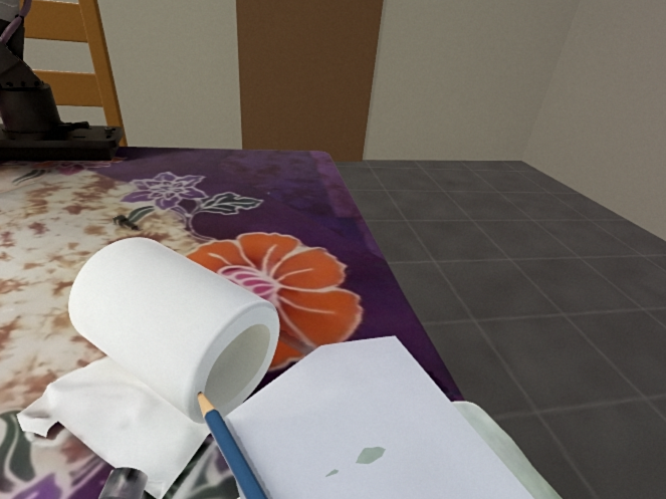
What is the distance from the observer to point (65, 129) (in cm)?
54.1

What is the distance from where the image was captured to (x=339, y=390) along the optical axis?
21.2cm

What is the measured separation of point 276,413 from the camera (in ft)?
0.643

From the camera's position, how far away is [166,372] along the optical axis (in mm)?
197

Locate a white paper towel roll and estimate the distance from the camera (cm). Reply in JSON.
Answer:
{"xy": [168, 309], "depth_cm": 20.7}

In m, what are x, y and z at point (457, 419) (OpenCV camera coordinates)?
(0.065, 0.089, 0.199)

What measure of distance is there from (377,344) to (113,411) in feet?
0.526

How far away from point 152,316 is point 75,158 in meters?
0.451

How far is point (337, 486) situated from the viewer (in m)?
0.166

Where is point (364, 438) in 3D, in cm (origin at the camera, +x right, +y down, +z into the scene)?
(1.5, 9.2, 18.7)

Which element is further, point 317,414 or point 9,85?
point 9,85

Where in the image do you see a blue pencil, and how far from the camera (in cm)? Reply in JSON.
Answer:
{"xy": [248, 486], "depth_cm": 15.7}

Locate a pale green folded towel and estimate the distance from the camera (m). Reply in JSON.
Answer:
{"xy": [491, 432], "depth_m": 0.195}

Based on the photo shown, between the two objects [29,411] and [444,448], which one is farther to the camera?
[29,411]

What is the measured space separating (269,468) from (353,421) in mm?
47

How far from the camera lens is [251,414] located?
194 millimetres

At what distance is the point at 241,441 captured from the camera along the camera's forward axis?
181mm

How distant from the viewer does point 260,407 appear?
0.651 ft

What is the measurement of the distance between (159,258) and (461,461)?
0.201 meters
